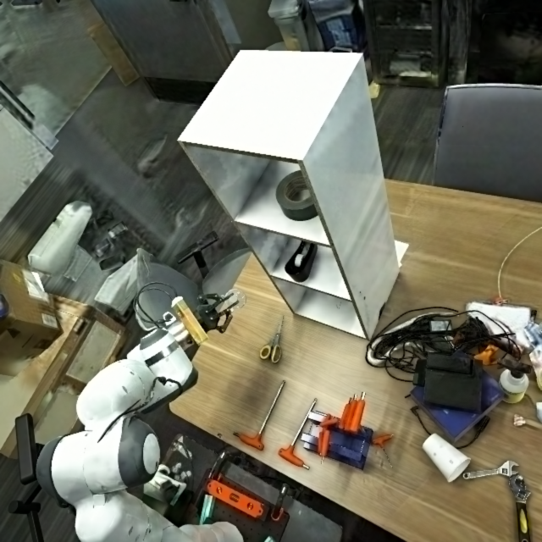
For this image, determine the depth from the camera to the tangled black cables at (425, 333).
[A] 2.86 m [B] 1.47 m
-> B
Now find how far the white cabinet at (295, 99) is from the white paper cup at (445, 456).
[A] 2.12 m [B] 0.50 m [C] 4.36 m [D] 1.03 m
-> D
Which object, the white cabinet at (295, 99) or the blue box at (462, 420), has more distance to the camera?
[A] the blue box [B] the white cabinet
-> A
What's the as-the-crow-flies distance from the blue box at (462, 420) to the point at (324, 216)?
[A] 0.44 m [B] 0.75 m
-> B
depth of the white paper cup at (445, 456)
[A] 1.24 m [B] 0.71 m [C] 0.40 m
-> A
